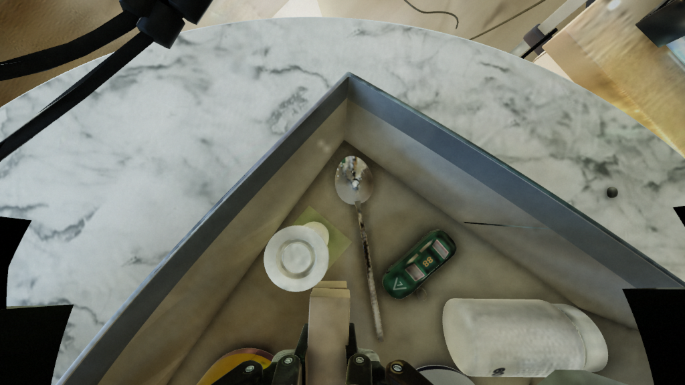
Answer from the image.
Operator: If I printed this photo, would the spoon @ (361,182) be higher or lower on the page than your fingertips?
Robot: higher
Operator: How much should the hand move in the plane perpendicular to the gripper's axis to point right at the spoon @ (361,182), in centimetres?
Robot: right by 2.7 / up by 11.4
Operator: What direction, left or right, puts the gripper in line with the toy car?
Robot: right
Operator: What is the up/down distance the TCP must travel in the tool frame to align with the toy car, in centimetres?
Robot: up by 3.7
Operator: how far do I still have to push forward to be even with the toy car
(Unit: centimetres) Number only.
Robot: 2.8
